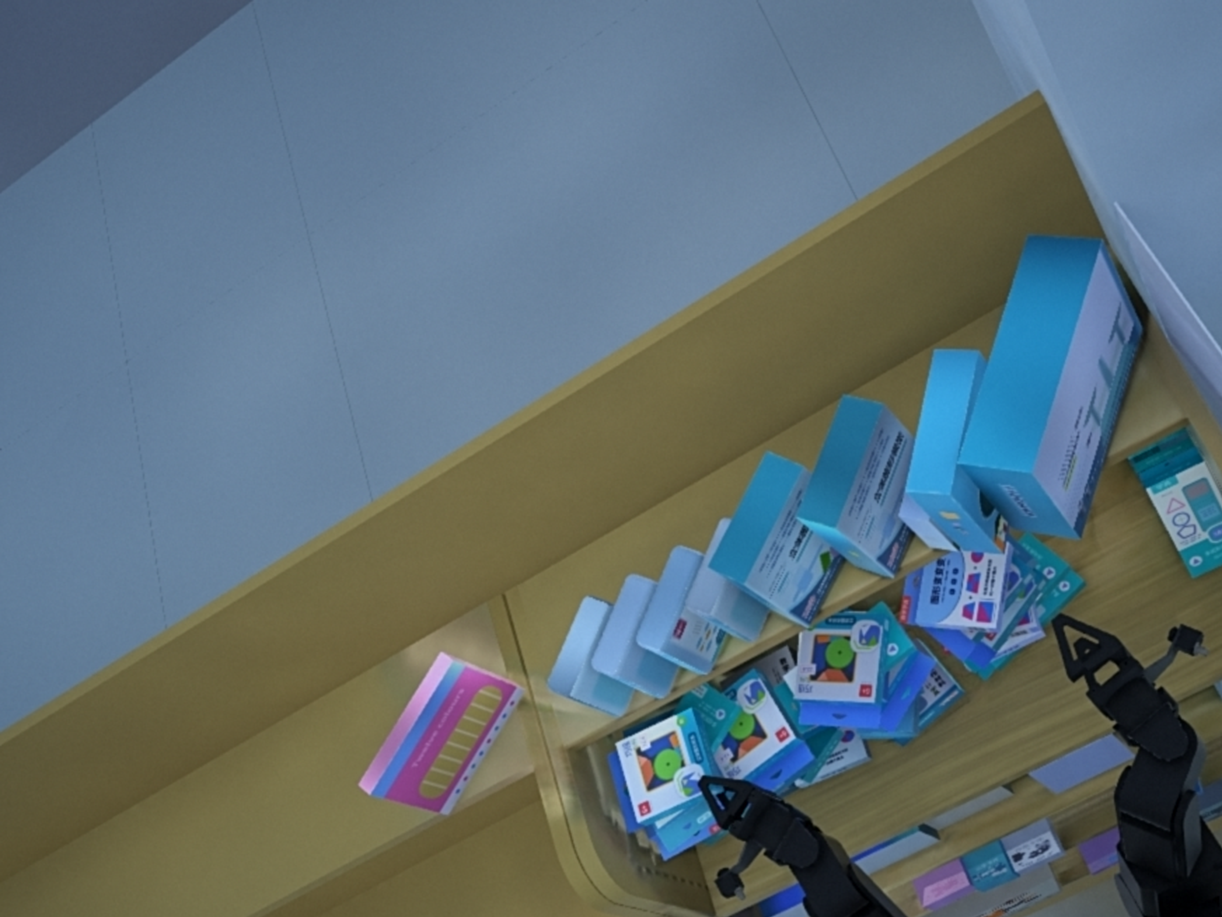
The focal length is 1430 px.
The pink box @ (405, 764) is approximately twenty-one centimetres in width.
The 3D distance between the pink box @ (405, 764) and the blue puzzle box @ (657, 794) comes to thirty-three centimetres.
